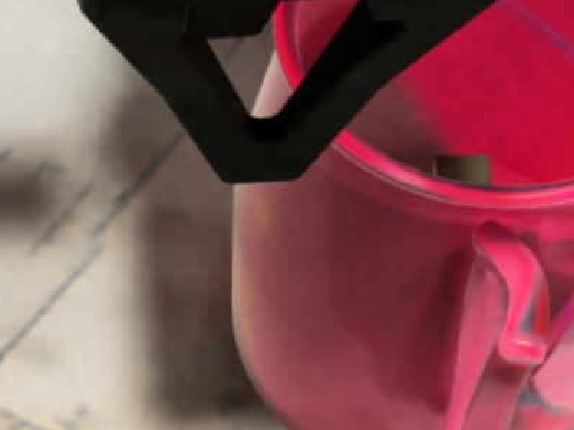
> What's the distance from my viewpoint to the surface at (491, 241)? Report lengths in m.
about 0.470 m
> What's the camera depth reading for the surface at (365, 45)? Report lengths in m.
about 0.394 m
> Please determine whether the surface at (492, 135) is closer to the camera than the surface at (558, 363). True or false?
false
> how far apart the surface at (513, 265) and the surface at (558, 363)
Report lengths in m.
about 0.059 m
